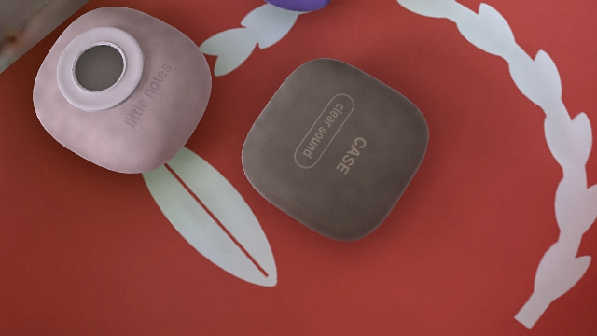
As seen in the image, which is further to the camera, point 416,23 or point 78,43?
point 416,23

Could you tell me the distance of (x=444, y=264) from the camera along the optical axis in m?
0.223

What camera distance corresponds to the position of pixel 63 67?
219 millimetres

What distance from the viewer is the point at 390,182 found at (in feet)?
0.682

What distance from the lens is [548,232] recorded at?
8.74 inches

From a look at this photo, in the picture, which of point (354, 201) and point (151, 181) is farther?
point (151, 181)

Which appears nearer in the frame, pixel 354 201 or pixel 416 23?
pixel 354 201

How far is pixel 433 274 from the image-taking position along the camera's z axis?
0.728 ft

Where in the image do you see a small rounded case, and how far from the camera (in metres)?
[318,175], 0.207 metres

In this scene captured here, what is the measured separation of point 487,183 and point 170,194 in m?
0.103

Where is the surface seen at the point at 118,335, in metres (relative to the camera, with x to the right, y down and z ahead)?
(-0.057, 0.053, 0.224)

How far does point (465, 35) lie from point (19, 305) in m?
0.172

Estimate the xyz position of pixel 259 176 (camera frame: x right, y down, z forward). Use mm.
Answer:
(-12, 3, 212)

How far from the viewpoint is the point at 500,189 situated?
0.748 ft

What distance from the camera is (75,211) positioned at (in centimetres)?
23.6

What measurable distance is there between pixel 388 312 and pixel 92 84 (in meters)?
0.114

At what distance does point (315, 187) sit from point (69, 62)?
3.36 inches

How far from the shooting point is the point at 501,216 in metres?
0.225
